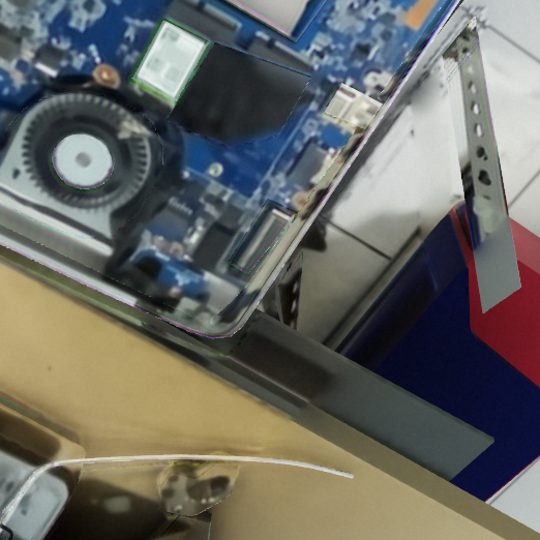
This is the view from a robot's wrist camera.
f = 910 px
Roughly how much farther back than the point at (340, 15) is the point at (25, 425)?
Around 75 mm

Quick one: the point at (256, 98) or the white wire located at (271, 459), which is farther out from the camera?
The white wire located at (271, 459)

What's the depth of the point at (252, 4) in this frame?
Around 275 mm

